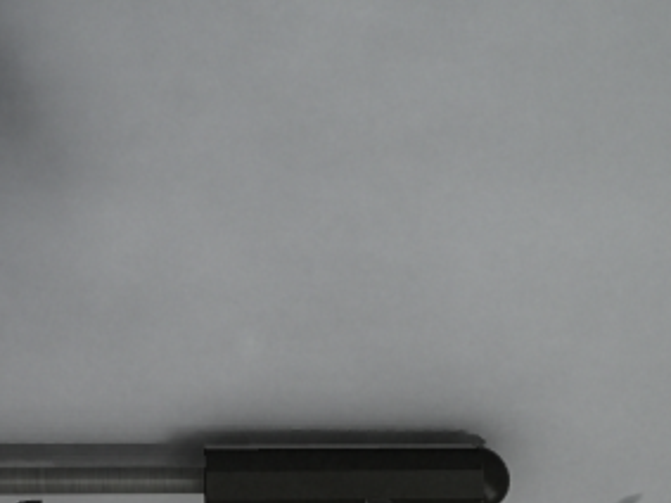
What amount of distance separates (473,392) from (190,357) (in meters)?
0.055

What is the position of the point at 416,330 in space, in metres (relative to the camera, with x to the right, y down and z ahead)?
(0.014, 0.014, 0.206)

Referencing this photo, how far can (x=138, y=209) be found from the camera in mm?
180

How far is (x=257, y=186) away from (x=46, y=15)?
0.146 feet

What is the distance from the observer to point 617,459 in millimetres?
238

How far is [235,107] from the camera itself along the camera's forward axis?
168mm

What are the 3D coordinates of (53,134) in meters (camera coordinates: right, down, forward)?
(-0.043, -0.018, 0.167)

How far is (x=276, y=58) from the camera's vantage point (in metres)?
0.162

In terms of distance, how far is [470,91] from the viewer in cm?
17.0

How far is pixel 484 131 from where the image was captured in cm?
17.6

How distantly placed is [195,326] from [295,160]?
0.041m

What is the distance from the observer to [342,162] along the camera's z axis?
177 mm

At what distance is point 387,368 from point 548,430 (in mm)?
39

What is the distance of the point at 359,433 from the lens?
8.87 inches

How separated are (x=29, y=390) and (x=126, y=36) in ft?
0.269

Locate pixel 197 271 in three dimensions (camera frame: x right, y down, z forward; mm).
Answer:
(-24, 3, 190)

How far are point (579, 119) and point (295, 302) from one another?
0.057 meters

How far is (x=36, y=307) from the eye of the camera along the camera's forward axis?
0.193m
